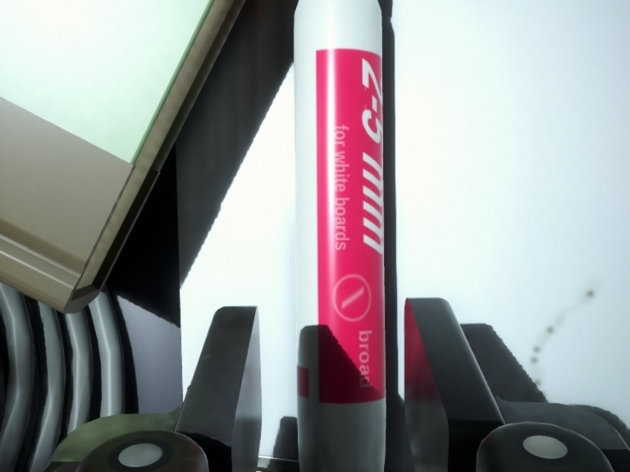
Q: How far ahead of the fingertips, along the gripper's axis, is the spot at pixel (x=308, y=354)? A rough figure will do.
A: 2 cm
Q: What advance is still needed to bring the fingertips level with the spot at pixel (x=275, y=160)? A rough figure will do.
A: 5 cm
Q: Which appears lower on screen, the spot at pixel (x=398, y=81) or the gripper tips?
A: The gripper tips
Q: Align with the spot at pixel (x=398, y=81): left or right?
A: Right
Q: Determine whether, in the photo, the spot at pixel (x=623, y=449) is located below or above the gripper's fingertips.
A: Below
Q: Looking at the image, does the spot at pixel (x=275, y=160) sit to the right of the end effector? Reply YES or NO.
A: NO
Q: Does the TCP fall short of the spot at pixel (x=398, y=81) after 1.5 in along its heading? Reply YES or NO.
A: YES
